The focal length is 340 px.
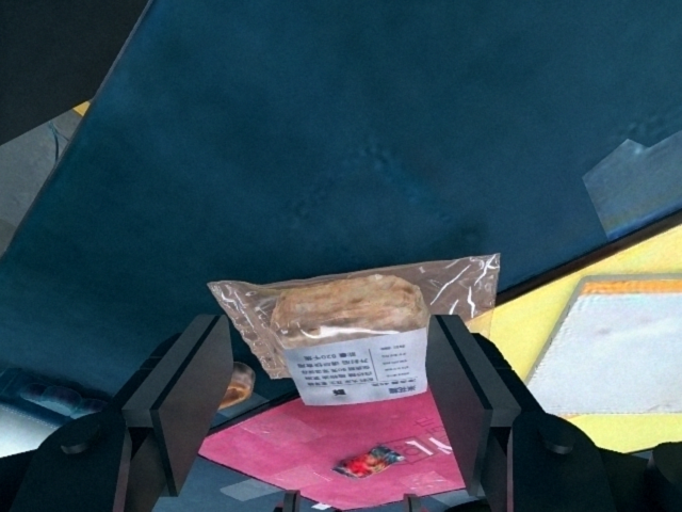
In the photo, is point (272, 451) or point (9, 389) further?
point (272, 451)

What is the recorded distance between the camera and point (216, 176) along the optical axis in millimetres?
156

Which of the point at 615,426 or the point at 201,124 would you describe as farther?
the point at 615,426

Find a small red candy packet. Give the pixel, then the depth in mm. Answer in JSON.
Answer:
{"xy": [387, 456], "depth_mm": 347}

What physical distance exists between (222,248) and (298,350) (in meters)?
0.068

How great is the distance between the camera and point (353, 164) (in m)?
0.151

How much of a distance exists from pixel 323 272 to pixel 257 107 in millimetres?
92

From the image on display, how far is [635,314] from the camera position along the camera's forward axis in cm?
19.7

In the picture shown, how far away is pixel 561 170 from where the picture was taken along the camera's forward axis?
15.1cm

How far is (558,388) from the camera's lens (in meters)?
0.251

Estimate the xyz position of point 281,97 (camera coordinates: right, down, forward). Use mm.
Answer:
(-23, -62, 134)

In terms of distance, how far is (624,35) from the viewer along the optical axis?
11.9cm

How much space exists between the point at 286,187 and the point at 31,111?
0.733ft

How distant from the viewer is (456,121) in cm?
13.8

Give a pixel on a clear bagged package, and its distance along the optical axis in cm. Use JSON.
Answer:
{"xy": [356, 324], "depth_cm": 16.5}

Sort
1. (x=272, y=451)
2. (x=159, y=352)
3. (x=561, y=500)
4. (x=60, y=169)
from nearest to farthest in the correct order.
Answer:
(x=561, y=500), (x=159, y=352), (x=60, y=169), (x=272, y=451)

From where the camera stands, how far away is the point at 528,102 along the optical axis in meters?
0.133

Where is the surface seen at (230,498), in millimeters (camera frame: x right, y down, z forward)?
(-151, 332, 470)

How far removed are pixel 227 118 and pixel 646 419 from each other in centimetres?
39.4
